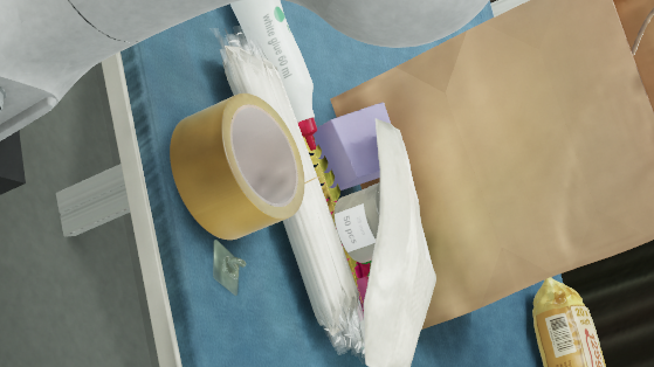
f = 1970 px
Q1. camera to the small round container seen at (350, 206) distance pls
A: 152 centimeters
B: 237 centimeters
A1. A: 152 centimeters

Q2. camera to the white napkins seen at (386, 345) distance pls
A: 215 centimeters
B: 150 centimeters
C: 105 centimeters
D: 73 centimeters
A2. B: 150 centimeters

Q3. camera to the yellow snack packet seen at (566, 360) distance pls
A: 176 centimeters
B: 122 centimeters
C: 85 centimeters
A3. A: 176 centimeters

